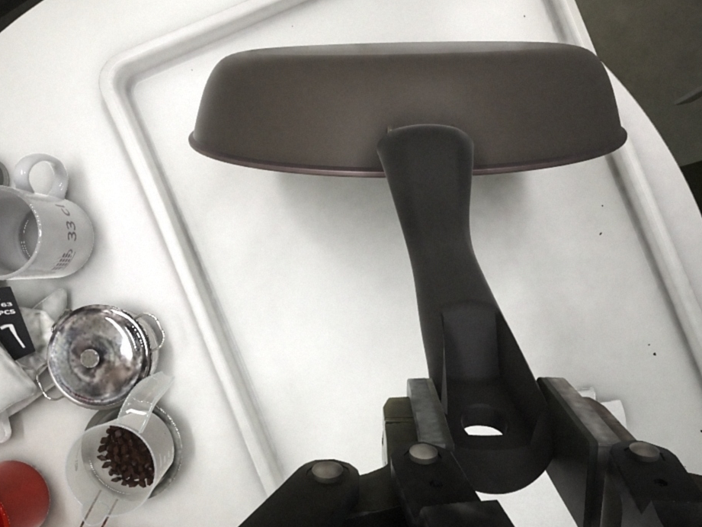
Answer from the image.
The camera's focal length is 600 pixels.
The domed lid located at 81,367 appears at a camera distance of 56 cm.
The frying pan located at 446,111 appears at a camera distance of 31 cm.
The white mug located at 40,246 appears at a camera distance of 51 cm.
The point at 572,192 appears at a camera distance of 59 cm.
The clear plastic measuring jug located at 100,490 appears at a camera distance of 55 cm.
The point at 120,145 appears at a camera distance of 61 cm.
